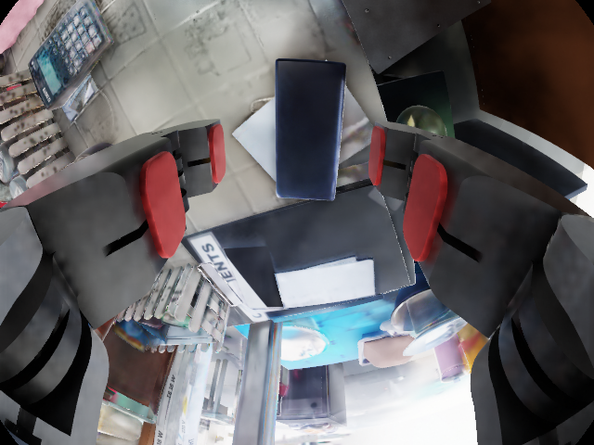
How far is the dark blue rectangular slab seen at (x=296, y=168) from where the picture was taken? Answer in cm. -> I'd say 26.7 cm.
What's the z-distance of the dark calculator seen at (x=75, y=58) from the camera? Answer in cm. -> Roughly 17.1 cm from the viewpoint.
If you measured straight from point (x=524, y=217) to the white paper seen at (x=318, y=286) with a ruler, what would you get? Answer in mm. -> That's roughly 372 mm.
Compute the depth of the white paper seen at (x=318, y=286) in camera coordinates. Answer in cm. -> Looks like 39.4 cm.
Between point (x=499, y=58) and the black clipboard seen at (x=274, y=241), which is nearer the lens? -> That's the black clipboard seen at (x=274, y=241).
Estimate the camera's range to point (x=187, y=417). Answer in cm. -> About 33.7 cm from the camera.
